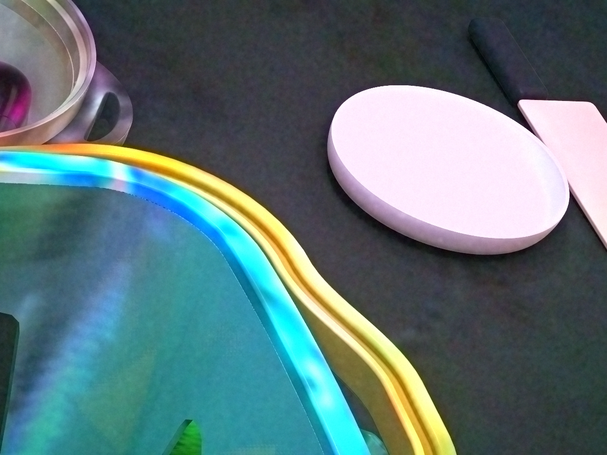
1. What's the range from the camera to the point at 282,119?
About 66.6 cm.
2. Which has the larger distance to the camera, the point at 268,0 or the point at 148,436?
The point at 268,0.
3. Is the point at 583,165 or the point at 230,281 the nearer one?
The point at 230,281.
